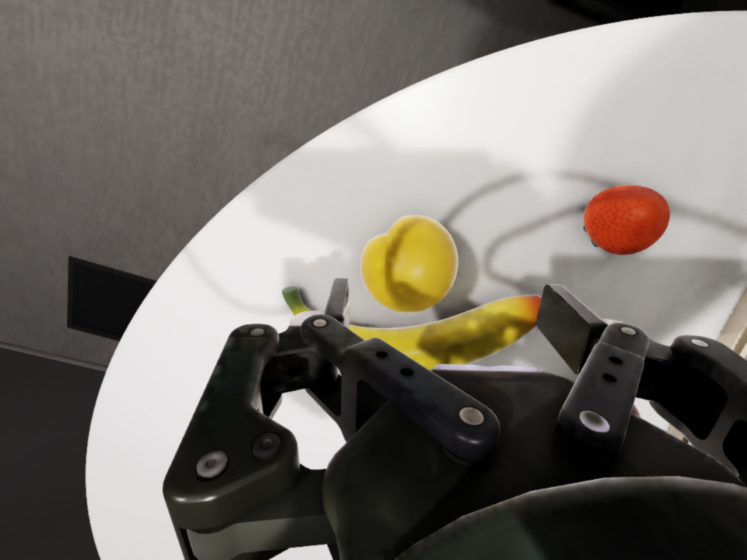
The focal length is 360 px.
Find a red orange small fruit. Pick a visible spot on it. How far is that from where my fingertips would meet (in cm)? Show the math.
Where the fingertips would meet: pixel (440, 287), depth ≈ 17.3 cm
Red orange small fruit: pixel (631, 227), depth ≈ 20.1 cm
Ahead = object depth − fingertip depth = 20.1 − 17.3 = 2.8 cm
Right of the fingertips ≈ 11.3 cm
Down from the fingertips ≈ -3.3 cm
Total distance = √(ahead² + right² + down²) = √(2.8² + 11.3² + (-3.3)²) = 12.1 cm
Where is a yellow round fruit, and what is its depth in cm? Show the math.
Position in the image: (416, 262)
Opposite edges: (370, 295), (451, 237)
Size in pixels = √((451 − 370)² + (295 − 237)²) = 100 px
True size ≈ 6.0 cm
Distance from the camera = focal length × true size / size in pixels = 360 × 6.0 / 100 = 21.6 cm
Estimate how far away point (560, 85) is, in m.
0.214
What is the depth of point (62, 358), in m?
1.154
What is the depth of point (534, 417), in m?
0.082
